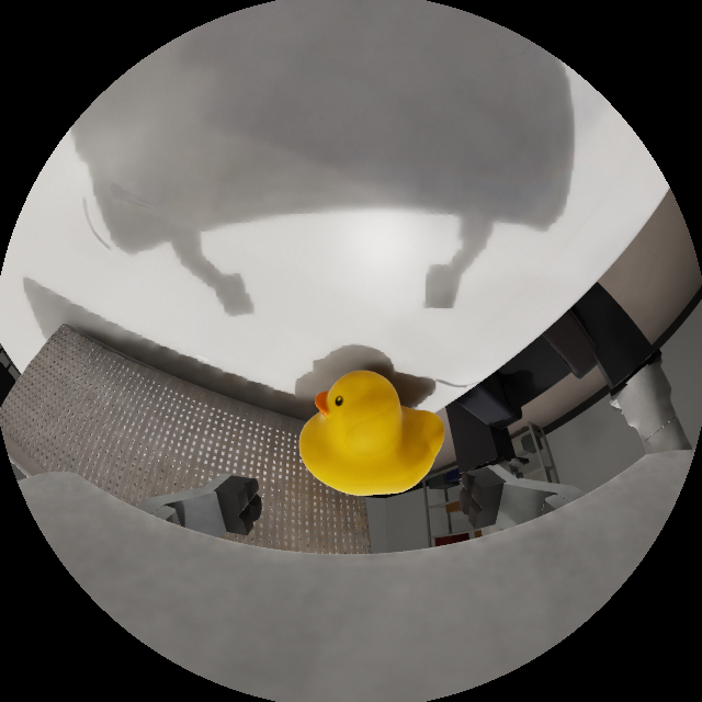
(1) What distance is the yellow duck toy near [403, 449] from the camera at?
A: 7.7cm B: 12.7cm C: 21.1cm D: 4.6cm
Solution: B: 12.7cm
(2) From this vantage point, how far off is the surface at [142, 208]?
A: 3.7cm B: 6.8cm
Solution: B: 6.8cm
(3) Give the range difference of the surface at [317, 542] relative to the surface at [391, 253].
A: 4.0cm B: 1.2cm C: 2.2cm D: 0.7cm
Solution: A: 4.0cm
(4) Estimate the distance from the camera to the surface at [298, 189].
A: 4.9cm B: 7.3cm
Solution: B: 7.3cm
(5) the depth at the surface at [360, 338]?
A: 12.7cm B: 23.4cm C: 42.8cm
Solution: A: 12.7cm
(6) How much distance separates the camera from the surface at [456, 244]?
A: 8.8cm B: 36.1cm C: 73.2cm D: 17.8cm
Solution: A: 8.8cm
